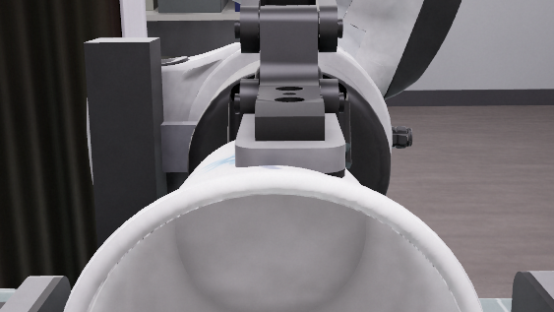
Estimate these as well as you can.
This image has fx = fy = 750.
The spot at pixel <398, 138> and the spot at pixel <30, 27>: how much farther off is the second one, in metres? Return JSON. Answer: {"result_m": 0.490}
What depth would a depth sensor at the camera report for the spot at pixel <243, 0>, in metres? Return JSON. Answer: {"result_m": 0.195}
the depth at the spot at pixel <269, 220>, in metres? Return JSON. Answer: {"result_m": 0.200}
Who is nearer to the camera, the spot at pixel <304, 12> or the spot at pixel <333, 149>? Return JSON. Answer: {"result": "spot at pixel <333, 149>"}
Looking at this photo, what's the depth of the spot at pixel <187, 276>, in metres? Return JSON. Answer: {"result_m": 0.202}
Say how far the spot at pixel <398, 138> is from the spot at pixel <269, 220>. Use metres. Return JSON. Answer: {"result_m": 0.139}
